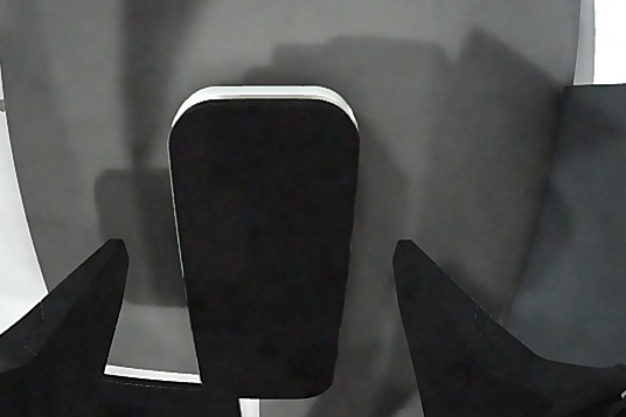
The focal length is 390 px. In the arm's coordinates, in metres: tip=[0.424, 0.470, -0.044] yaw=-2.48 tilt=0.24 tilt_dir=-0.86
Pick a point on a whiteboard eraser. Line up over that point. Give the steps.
Whiteboard eraser: at (242, 185)
Where the gripper would land: (259, 248)
Gap right in the image ~ -0.005 m
Gap up in the image ~ 0.021 m
Image right, in the arm's axes = (cos(yaw), sin(yaw)) = (cos(-2.48), sin(-2.48)) = (-0.789, -0.614)
Image up, in the arm's axes = (-sin(yaw), cos(yaw)) = (0.614, -0.789)
Move = gap right * image right + gap up * image up = -0.005 * (-0.789, -0.614) + 0.021 * (0.614, -0.789) = (0.017, -0.013) m
Goal = tip + move = (0.424, 0.470) + (0.017, -0.013) = (0.441, 0.457) m
Distance to move = sqrt(0.017**2 + (-0.013)**2) = 0.021 m
Lined up before moving (within 0.02 m)? 0.021 >= 0.02, so no
